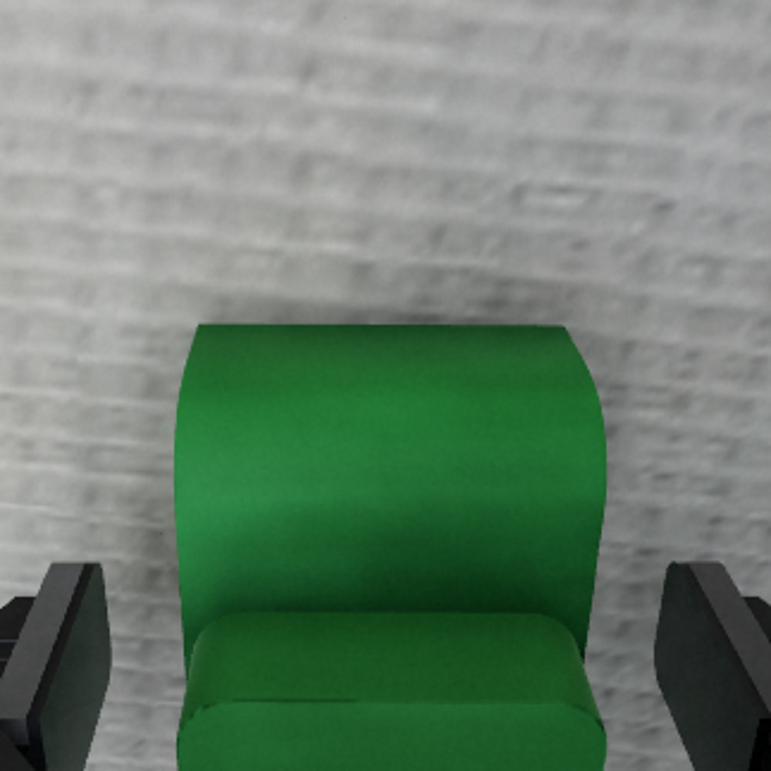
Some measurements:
> Give the horizontal offset in the image from the fingertips to the point at (626, 187). Use inches. Answer in JSON. Positive means right.
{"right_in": 1.5}
> How far away from the fingertips is the point at (32, 442) in inches? Answer in JSON.
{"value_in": 2.8}
> Along the tool's pointing axis, how far past the tip is the point at (626, 187) in inches? Answer in JSON.
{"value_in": 1.2}
> In the gripper's frame of reference, is the point at (626, 187) up or down from the jaws' axis, and how much in inches? Answer in JSON. Use signs: + is down.
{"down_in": -2.2}
